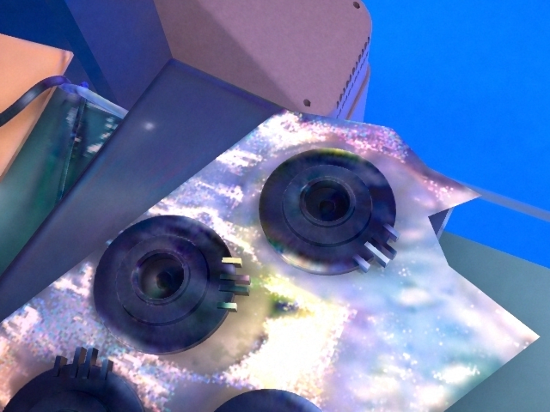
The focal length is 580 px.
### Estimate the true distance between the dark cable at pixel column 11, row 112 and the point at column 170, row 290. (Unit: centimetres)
roughly 16.4 cm

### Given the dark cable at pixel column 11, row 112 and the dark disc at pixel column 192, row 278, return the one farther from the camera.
the dark cable

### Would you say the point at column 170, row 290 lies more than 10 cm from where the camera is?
yep

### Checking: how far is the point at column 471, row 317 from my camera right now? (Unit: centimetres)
roughly 21.4 cm

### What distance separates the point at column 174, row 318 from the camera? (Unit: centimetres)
roughly 21.0 cm

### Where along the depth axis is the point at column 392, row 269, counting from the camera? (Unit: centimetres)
roughly 22.3 cm

